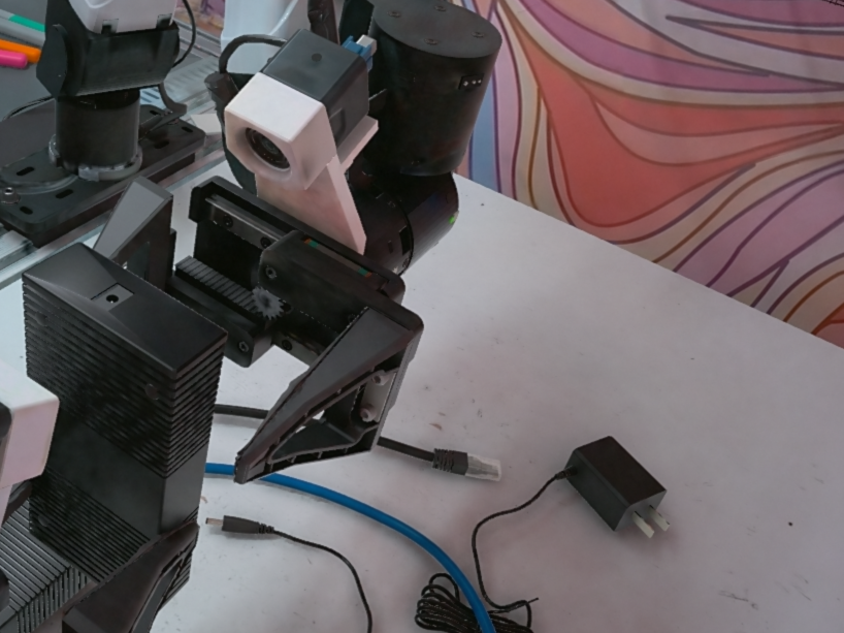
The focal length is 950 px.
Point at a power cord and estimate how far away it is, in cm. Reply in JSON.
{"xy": [368, 620], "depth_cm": 48.8}
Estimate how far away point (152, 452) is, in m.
0.32
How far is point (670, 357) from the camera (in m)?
0.71
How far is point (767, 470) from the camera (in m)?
0.63
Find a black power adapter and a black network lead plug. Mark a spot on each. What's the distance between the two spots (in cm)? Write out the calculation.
Black power adapter: pixel (599, 487), depth ≈ 56.7 cm
Black network lead plug: pixel (492, 469), depth ≈ 58.2 cm
Gap across the image ≈ 6.2 cm
Depth gap = 58.2 - 56.7 = 1.5 cm
Straight-line distance = √(gap across the image² + depth gap²) = √(6.2² + 1.5²) = 6.4 cm
